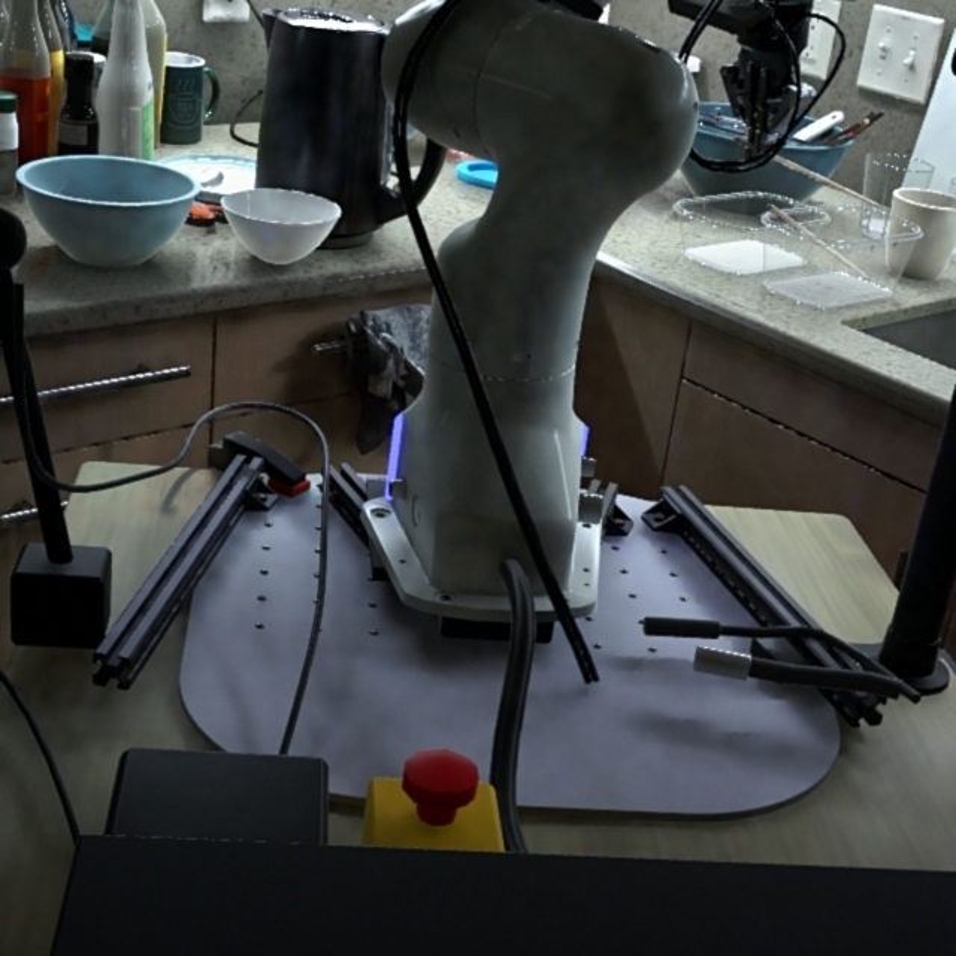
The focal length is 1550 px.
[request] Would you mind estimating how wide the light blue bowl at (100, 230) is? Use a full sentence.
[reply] The light blue bowl at (100, 230) has a width of 16 centimeters.
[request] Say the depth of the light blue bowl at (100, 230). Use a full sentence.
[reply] The distance from the camera to the light blue bowl at (100, 230) is 153 centimeters.
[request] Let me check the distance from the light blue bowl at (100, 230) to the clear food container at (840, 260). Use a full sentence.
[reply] The real-world distance between the light blue bowl at (100, 230) and the clear food container at (840, 260) is approximately 80 centimeters.
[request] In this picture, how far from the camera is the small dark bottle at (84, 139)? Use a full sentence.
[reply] Seen from the camera, the small dark bottle at (84, 139) lies at a depth of 177 centimeters.
